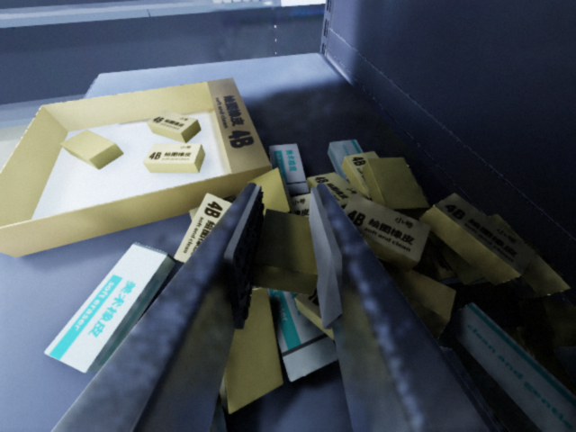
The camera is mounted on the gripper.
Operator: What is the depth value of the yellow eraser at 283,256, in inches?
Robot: Approx. 2.7 in
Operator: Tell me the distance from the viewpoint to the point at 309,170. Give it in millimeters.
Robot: Approx. 158 mm
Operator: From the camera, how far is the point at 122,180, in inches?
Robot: Approx. 5.8 in
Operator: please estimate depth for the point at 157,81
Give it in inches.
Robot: Approx. 9.5 in
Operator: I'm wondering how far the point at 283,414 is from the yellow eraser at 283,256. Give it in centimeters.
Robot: Approx. 6.7 cm
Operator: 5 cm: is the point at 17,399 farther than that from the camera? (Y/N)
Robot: Y
